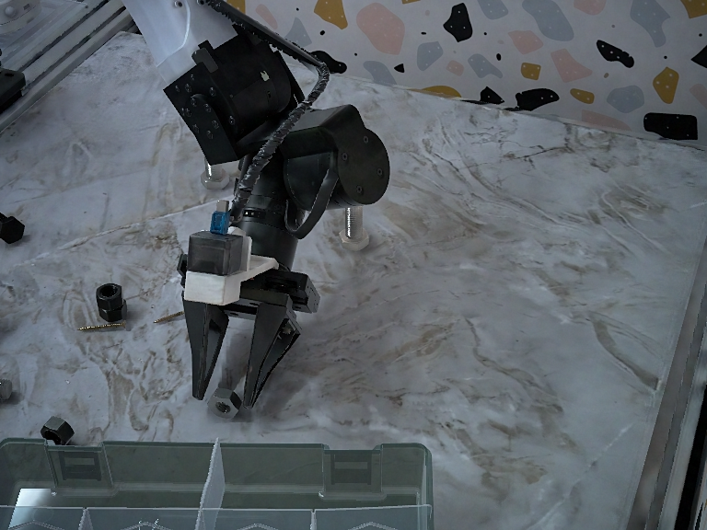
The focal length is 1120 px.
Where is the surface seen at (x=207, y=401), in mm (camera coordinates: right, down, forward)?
(-112, 105, 857)

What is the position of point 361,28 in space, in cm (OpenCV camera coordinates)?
(0.9, -26.8, 126.8)

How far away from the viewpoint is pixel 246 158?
2.878 ft

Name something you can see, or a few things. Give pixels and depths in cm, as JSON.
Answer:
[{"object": "black nut", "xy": [103, 290], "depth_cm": 92.2}, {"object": "black screw", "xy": [7, 230], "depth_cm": 99.6}, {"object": "silver nut", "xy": [222, 394], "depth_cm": 83.2}]

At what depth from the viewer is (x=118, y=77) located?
122.9cm

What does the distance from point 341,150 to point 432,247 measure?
22.3 centimetres

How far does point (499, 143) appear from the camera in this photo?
112.6 centimetres

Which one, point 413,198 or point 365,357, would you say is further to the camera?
point 413,198

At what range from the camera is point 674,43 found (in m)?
1.13

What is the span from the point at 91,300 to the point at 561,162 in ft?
1.55

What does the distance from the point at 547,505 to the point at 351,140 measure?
294 mm

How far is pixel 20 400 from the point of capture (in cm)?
85.8

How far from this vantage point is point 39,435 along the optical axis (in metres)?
0.83

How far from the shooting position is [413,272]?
0.97 m

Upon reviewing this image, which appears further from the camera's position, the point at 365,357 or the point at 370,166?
the point at 365,357

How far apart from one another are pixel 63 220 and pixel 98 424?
263mm

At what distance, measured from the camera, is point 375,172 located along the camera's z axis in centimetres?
82.6

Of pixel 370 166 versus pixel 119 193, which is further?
pixel 119 193
